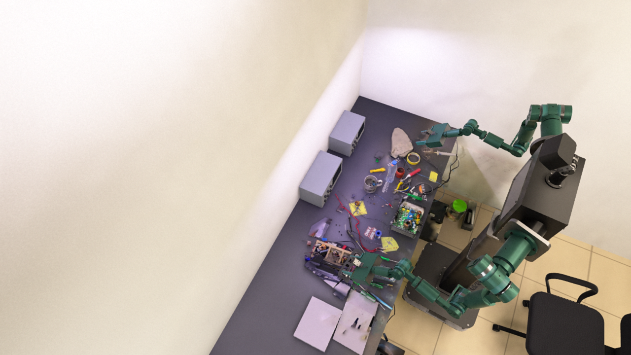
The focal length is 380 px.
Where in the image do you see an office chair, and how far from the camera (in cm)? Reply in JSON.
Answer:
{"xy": [579, 329], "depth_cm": 236.6}

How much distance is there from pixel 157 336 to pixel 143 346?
0.069 metres

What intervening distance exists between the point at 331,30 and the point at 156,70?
117.4 centimetres

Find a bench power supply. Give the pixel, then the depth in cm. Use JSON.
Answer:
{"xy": [349, 136], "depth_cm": 256.2}

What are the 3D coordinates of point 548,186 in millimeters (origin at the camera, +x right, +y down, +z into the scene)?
(864, 34, 1412)

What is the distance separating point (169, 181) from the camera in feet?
3.730

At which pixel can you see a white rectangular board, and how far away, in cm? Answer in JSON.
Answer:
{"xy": [364, 314], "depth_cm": 210.2}

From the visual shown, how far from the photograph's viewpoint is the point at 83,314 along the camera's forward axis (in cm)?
100.7

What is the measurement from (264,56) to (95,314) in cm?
97.4

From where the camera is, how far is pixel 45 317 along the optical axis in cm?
89.2

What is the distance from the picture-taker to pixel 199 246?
146.7cm

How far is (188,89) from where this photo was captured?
1.056 metres

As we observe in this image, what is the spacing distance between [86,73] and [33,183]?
23.7 cm

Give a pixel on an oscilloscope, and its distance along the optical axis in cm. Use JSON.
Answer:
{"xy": [331, 165], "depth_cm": 243.4}

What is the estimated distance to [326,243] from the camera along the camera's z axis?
7.493 ft

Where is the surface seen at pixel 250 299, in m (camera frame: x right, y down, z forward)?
(-0.371, 0.694, 2.169)

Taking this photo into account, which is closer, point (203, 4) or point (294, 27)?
point (203, 4)

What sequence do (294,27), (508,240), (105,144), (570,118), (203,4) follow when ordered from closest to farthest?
(105,144)
(203,4)
(508,240)
(294,27)
(570,118)

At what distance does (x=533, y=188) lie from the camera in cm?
140.9

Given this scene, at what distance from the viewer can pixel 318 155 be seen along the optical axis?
2477 millimetres

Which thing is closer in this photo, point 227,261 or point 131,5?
point 131,5
